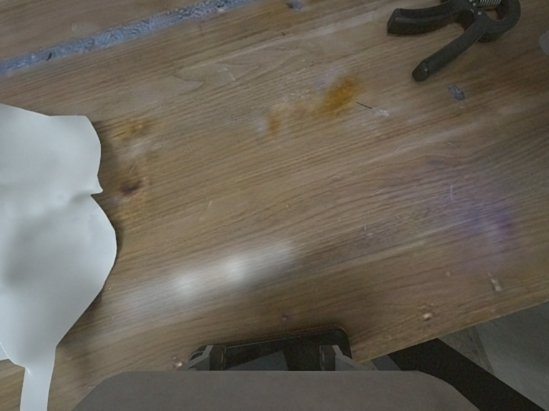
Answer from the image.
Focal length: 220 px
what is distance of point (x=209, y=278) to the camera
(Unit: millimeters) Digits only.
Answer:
246
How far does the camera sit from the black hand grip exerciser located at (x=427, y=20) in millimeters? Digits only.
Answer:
255
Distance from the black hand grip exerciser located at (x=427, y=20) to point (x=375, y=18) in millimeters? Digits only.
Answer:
59
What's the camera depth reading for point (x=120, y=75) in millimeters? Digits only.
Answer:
274
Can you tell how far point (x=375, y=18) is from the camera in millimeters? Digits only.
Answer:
280
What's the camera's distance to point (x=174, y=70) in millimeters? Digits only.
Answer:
274
